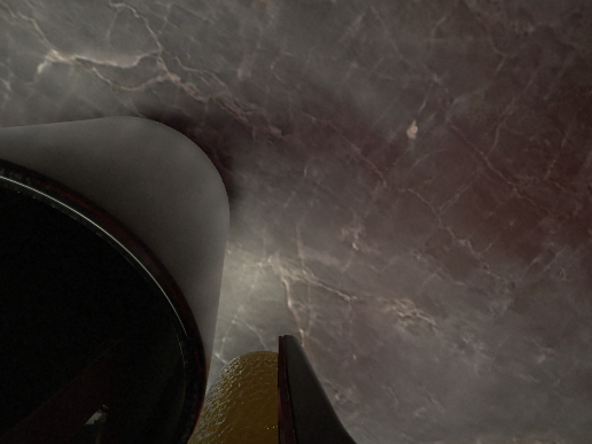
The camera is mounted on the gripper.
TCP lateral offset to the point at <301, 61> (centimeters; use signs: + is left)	-2.7
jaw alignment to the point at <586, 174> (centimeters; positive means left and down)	-15.5, -1.6
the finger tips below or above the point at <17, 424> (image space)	above
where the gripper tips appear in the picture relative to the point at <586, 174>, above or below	below
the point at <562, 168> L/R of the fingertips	right
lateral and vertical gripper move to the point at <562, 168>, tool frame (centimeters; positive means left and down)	-14.3, -2.0
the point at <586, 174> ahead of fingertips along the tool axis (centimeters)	9.2
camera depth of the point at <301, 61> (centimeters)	13.8
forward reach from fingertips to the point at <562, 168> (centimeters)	9.2
